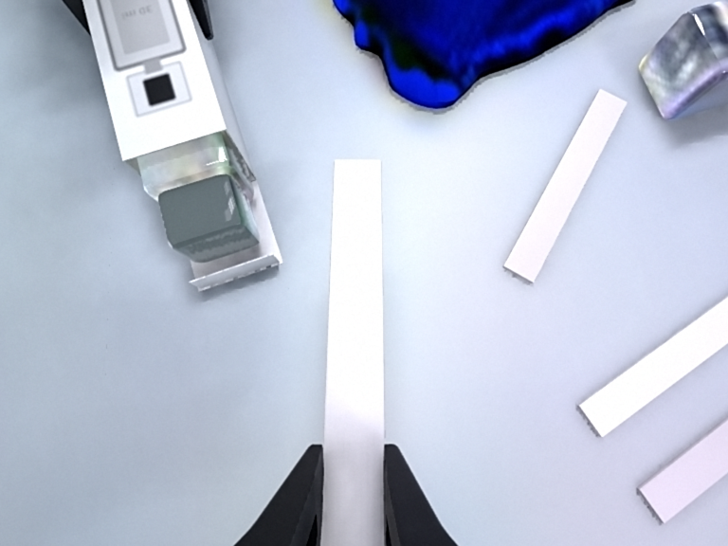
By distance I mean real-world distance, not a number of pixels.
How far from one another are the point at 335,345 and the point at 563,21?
214 millimetres

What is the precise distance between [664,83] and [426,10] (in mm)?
127

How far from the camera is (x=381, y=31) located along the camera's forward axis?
212 millimetres

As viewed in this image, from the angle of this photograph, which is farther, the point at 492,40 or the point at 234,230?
the point at 492,40

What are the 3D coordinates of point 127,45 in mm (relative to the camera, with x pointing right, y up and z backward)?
(-97, 93, -174)

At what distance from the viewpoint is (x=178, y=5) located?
0.585 feet

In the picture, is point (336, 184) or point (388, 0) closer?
point (336, 184)

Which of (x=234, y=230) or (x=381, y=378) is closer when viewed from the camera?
(x=381, y=378)

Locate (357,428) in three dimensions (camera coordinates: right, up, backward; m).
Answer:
(-0.002, -0.040, -0.108)

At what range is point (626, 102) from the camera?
213 millimetres

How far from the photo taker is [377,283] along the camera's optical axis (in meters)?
0.122

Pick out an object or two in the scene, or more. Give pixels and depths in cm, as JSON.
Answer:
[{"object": "bottle", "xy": [695, 62], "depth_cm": 18.8}, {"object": "white strip", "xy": [358, 302], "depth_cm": 12.0}]

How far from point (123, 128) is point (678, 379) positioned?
0.256 metres

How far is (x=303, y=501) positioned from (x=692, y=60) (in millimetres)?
243

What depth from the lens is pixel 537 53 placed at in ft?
0.722

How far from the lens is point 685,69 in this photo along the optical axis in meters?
0.194

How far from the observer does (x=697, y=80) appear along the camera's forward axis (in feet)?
0.623

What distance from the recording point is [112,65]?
172mm
